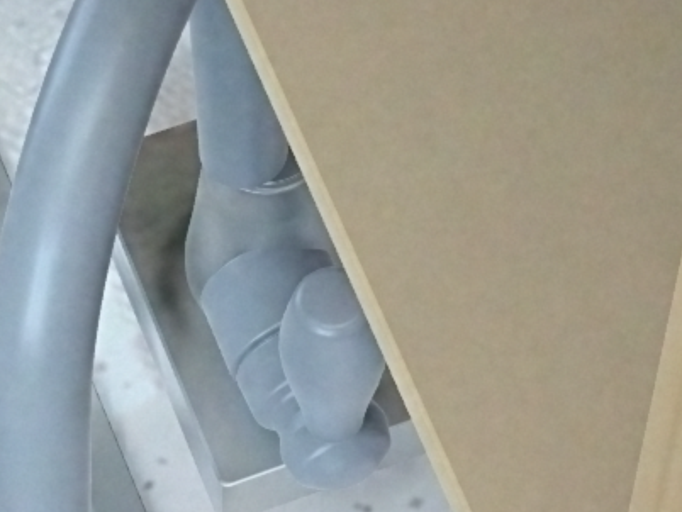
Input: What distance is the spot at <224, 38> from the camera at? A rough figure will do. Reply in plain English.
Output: The distance between the lens and the spot at <224, 38> is 59 centimeters.
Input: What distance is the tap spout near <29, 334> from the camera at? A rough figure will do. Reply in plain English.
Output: The distance between the lens and the tap spout near <29, 334> is 51 centimeters.
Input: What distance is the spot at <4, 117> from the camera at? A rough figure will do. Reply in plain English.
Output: The distance between the lens and the spot at <4, 117> is 74 centimeters.
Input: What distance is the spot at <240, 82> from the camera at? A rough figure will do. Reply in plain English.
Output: The distance between the lens and the spot at <240, 82> is 61 centimeters.
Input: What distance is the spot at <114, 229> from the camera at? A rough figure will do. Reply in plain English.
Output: The distance between the lens and the spot at <114, 229> is 51 centimeters.
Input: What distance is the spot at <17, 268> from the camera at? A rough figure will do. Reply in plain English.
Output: The distance between the lens and the spot at <17, 268> is 50 centimeters.
